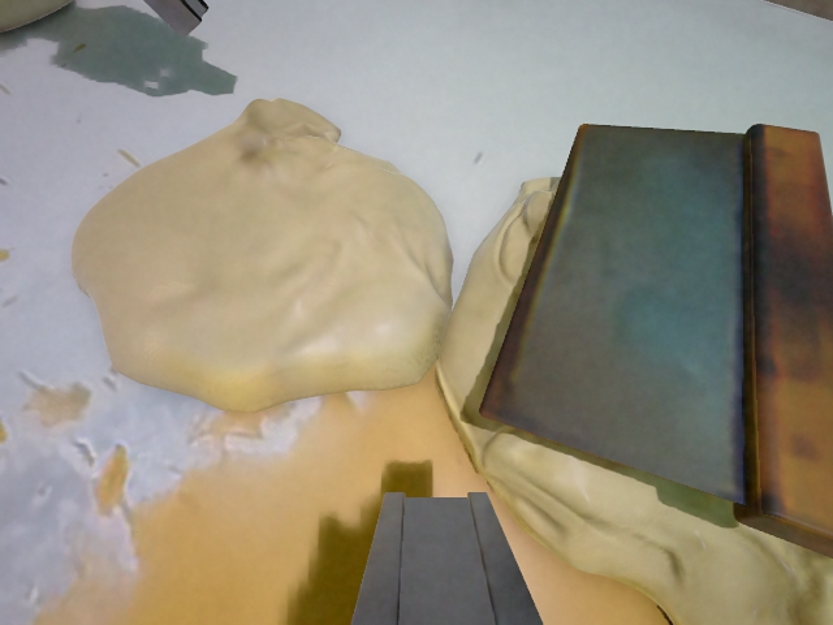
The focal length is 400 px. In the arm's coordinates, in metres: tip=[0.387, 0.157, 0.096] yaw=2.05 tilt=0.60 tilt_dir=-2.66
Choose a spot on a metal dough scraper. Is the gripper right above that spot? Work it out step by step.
Metal dough scraper: at (736, 271)
Spot straight below the gripper: (425, 530)
Error right in the picture ~ 0.131 m
Error up in the picture ~ 0.098 m
Picture right, in the arm's axes = (cos(yaw), sin(yaw)) = (cos(2.05), sin(2.05)) = (-0.461, 0.887)
Picture up, in the arm's axes = (-sin(yaw), cos(yaw)) = (-0.887, -0.461)
Move = error right * picture right + error up * picture up = 0.131 * (-0.461, 0.887) + 0.098 * (-0.887, -0.461) = (-0.147, 0.071) m
Target = tip + move = (0.387, 0.157) + (-0.147, 0.071) = (0.240, 0.228) m
Distance to move = sqrt((-0.147)**2 + 0.071**2) = 0.163 m
Lined up (within 0.02 m)? 0.163 >= 0.02, so no
